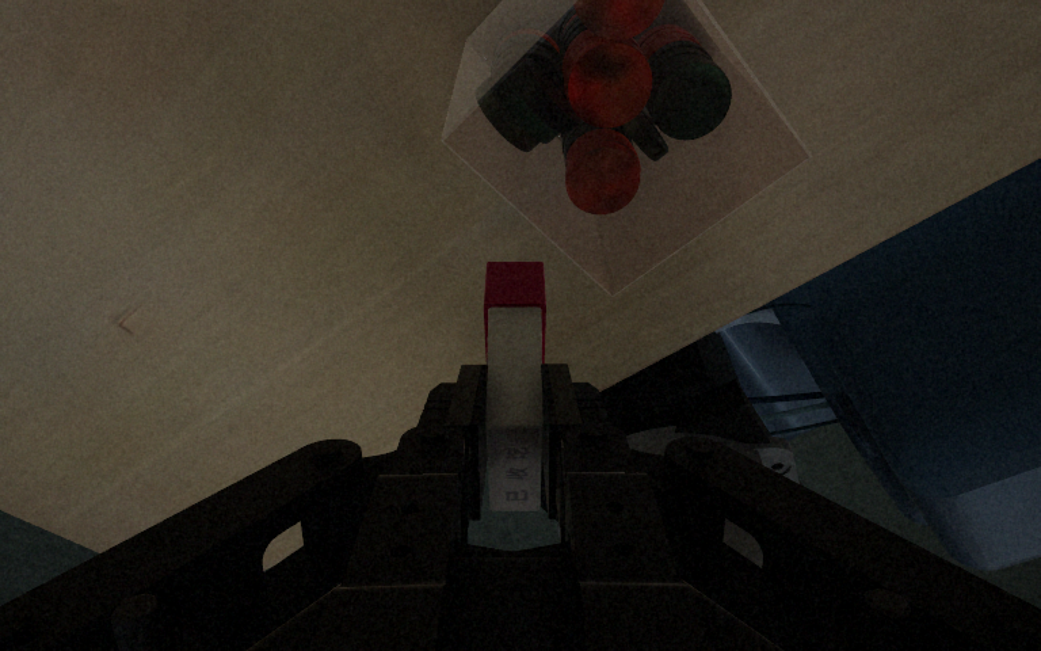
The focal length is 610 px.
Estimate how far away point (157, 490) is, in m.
0.488
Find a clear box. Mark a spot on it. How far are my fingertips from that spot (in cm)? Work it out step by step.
Where the fingertips would meet: at (514, 410), depth ≈ 15.4 cm
Clear box: at (595, 125), depth ≈ 18.4 cm
Forward = object depth - fingertip depth = 18.4 - 15.4 = 3.0 cm
Right of the fingertips ≈ 2.4 cm
Down from the fingertips ≈ -8.1 cm
Distance = √(forward² + right² + down²) = √(3.0² + 2.4² + (-8.1)²) = 9.0 cm
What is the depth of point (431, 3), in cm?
26.7
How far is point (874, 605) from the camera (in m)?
0.074
